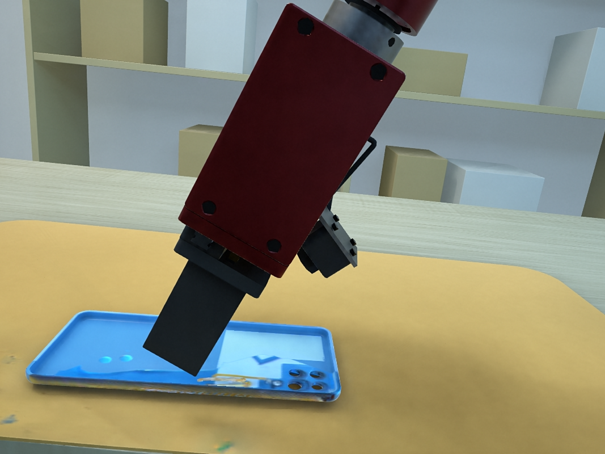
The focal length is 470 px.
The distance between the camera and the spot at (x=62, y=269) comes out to 38cm.
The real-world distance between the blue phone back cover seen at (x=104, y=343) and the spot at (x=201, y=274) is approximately 12cm.
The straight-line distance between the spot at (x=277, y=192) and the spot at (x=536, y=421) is 20cm.
